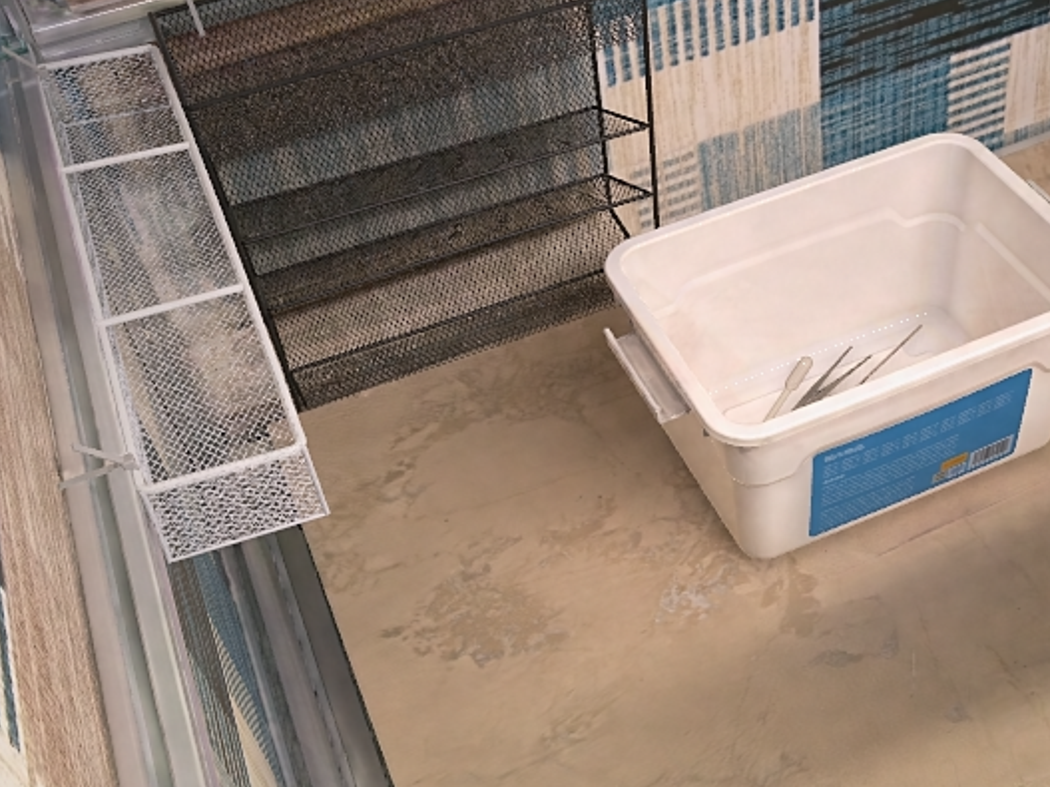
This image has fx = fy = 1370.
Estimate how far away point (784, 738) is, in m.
0.94
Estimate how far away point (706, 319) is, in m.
1.12
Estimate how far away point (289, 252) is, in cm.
115.8
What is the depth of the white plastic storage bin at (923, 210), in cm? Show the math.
Physical size ≈ 26.7 cm
Opposite edges: (811, 175), (939, 490)
Apparent size = √((939 − 811)² + (490 − 175)²) = 340 px
Distance = focal length × physical size ÷ apparent size = 1370 × 26.7 ÷ 340 = 107.6 cm
